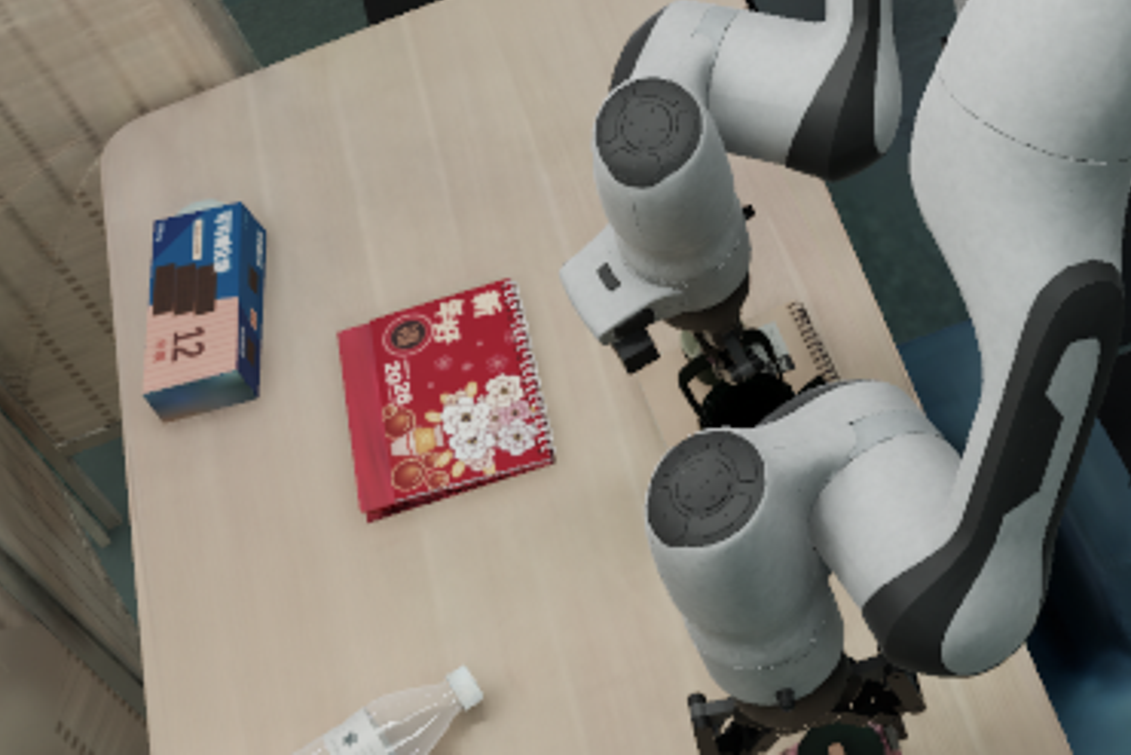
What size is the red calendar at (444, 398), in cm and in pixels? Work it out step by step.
Real size: about 17.5 cm
Edges: (349, 427), (537, 370)
Apparent size = sqrt((537 - 349)^2 + (427 - 370)^2) = 196 px
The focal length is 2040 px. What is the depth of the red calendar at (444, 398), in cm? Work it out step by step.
Depth = focal length * real size / apparent size = 2040 * 17.5 / 196 = 182.1 cm
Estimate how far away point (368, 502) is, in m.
1.75
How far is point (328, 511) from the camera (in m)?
1.78
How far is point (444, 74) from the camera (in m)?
2.09
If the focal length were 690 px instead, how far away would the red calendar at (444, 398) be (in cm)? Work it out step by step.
Depth = focal length * real size / apparent size = 690 * 17.5 / 196 = 61.6 cm
